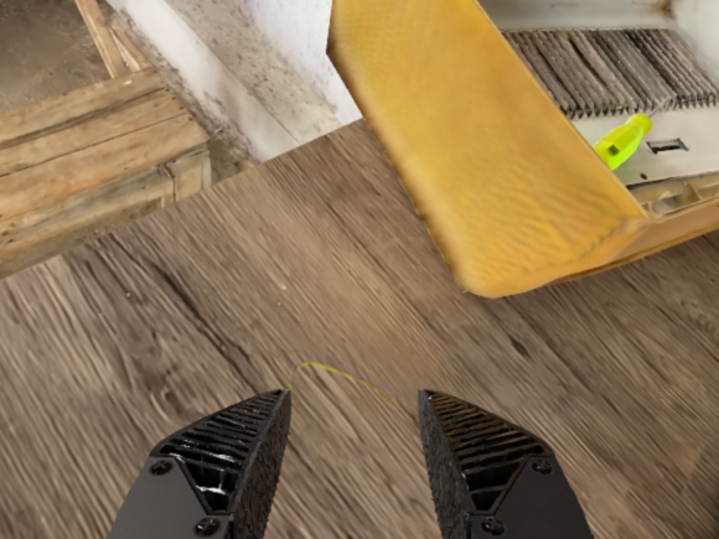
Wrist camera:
the neon yellow screwdriver seen at (616,154) camera range (centimetres): 37
pixel (109,8) depth estimate (centimetres): 152
pixel (60,205) depth estimate (centimetres): 73
